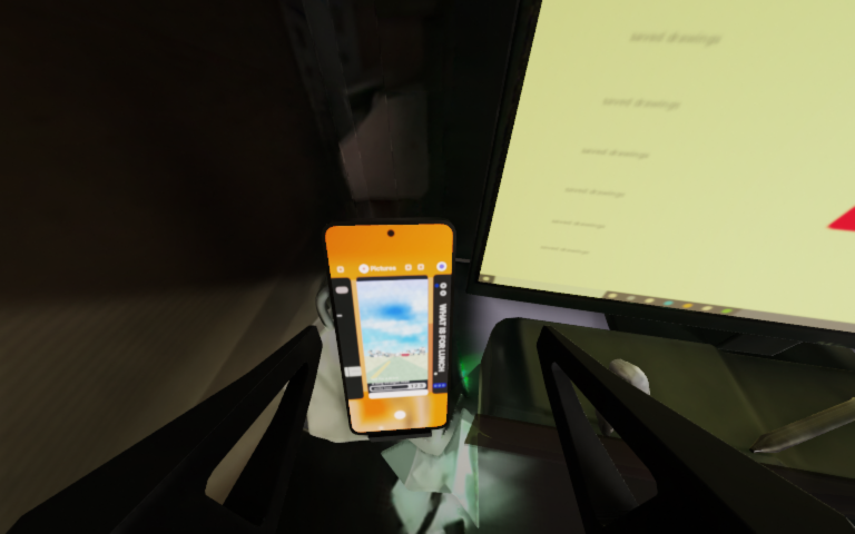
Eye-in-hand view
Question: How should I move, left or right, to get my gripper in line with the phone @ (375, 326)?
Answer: Left

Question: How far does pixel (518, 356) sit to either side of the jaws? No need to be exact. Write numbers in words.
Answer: Right: six centimetres

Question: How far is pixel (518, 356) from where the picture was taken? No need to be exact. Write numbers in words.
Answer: Eighteen centimetres

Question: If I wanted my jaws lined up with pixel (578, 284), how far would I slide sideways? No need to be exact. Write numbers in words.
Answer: Right: eleven centimetres

